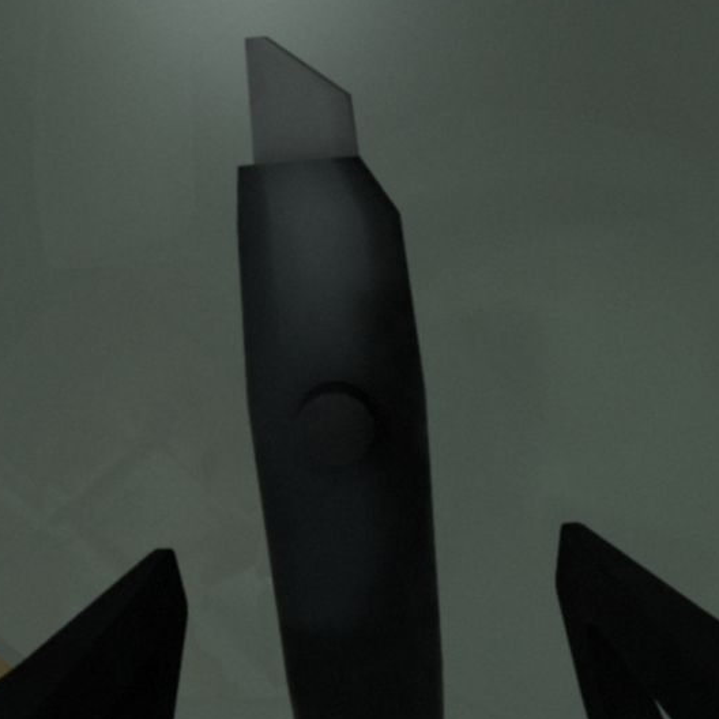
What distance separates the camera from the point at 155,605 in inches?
3.71

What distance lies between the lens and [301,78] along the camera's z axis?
0.09m

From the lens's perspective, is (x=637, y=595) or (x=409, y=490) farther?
(x=409, y=490)

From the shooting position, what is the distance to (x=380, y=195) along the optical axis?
0.291 ft

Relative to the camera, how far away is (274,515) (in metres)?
0.10

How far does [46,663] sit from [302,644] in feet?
0.14

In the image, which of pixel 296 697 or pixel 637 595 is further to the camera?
pixel 296 697

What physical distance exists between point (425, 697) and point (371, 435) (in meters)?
0.05

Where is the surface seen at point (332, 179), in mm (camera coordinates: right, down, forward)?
(-4, -24, 88)

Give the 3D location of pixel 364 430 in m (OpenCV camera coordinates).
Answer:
(0.001, 0.010, 0.091)

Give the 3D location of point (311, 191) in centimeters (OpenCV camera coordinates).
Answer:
(-0.6, -2.3, 8.8)

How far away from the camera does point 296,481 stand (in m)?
0.10

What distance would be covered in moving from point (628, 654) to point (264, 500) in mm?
54

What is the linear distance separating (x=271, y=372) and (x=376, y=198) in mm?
28

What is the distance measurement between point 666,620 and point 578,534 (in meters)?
0.03

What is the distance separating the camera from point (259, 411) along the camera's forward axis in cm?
9.5

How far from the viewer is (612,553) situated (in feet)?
0.29

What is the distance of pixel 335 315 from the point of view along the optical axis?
0.09 meters

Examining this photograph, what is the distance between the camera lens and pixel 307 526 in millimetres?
99

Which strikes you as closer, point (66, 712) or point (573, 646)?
point (66, 712)

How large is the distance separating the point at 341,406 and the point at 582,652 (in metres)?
0.05
